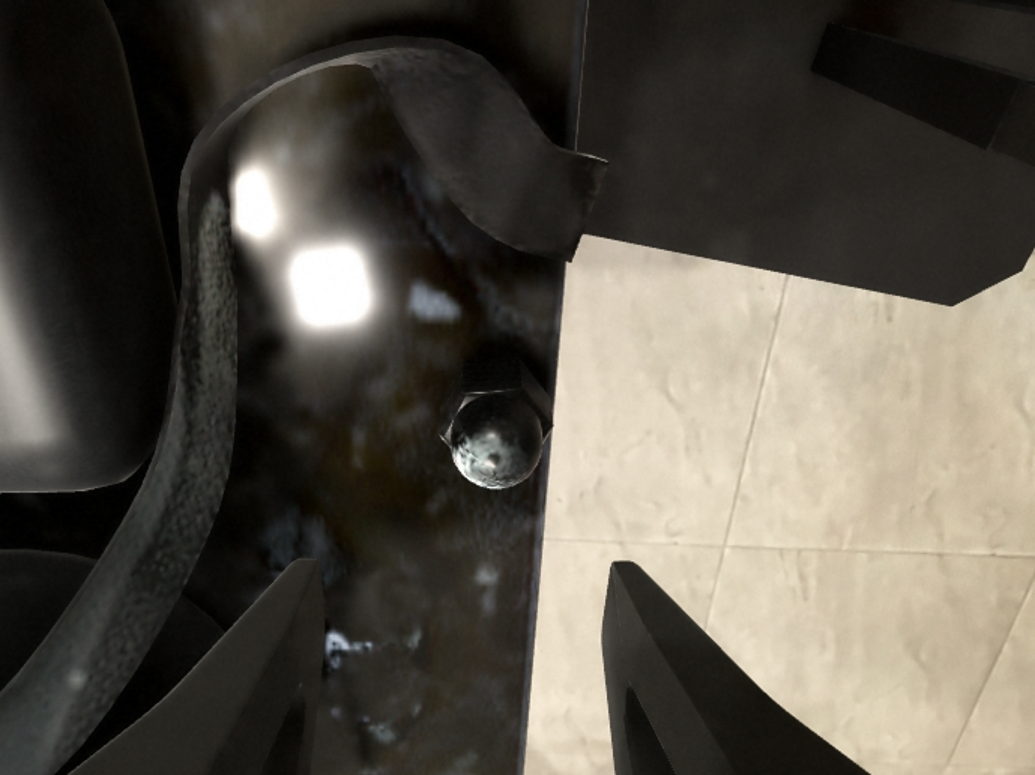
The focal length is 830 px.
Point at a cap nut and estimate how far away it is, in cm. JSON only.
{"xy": [506, 401], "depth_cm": 14.4}
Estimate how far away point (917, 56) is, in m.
0.699
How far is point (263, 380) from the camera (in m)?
0.159
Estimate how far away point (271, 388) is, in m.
0.160
